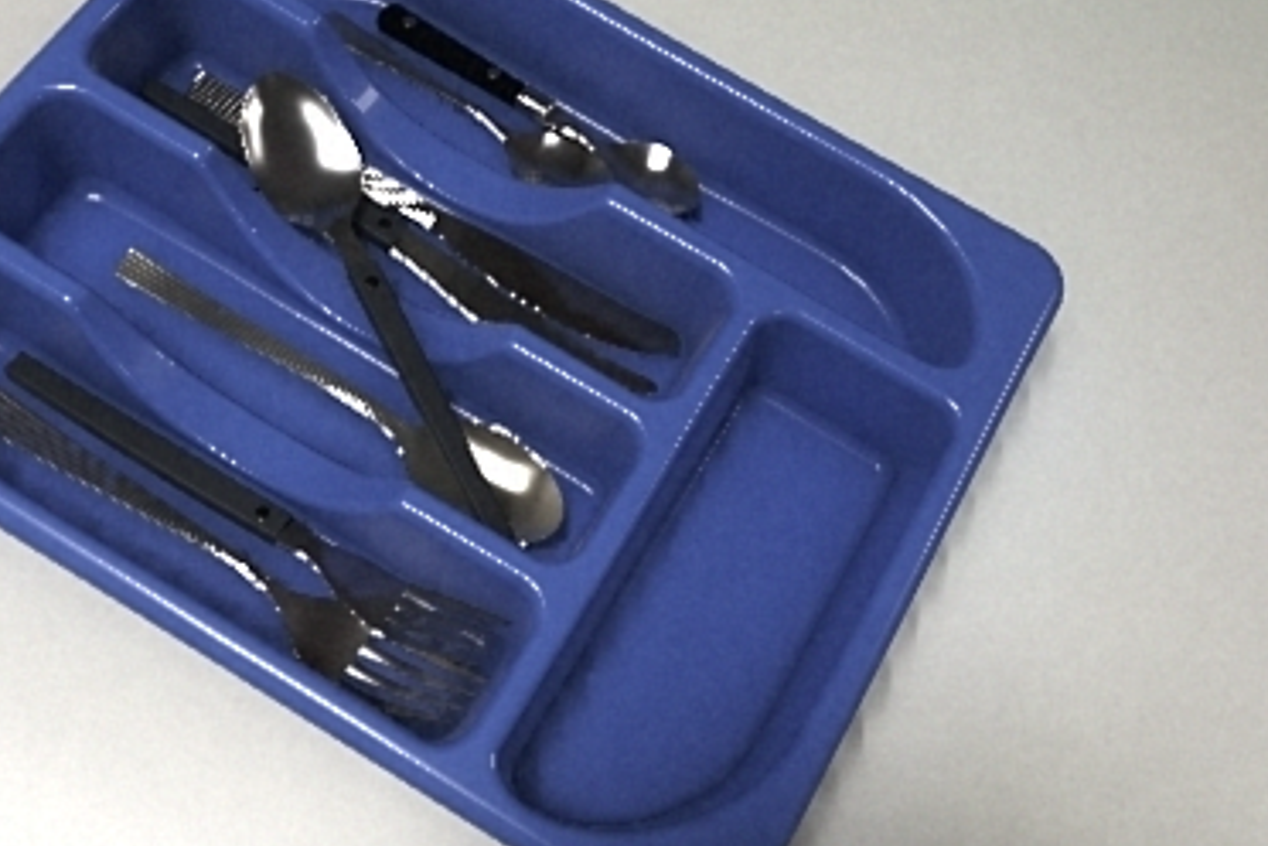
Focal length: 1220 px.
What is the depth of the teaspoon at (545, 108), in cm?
48.1
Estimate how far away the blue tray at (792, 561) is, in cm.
40.5
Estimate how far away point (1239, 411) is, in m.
0.483
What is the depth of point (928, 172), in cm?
50.1
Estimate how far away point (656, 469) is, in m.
0.393
